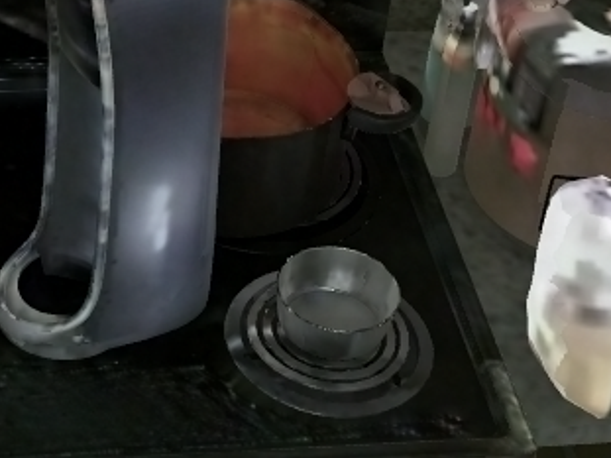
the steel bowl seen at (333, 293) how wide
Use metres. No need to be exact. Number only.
0.1
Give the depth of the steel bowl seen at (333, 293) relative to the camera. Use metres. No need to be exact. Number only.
1.8
